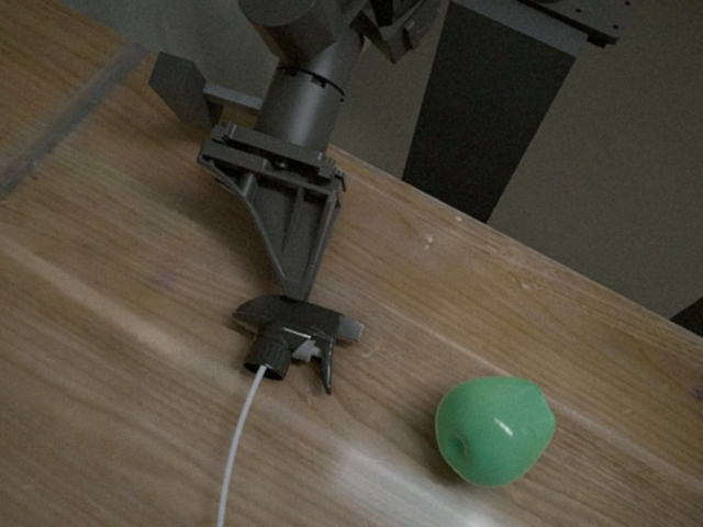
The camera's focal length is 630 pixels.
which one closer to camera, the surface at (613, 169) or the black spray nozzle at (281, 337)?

black spray nozzle at (281, 337)

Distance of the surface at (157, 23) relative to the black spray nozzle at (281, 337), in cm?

67.7

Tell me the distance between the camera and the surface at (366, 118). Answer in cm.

166.9

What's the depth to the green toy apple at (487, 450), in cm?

38.2

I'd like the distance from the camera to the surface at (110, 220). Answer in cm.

50.1

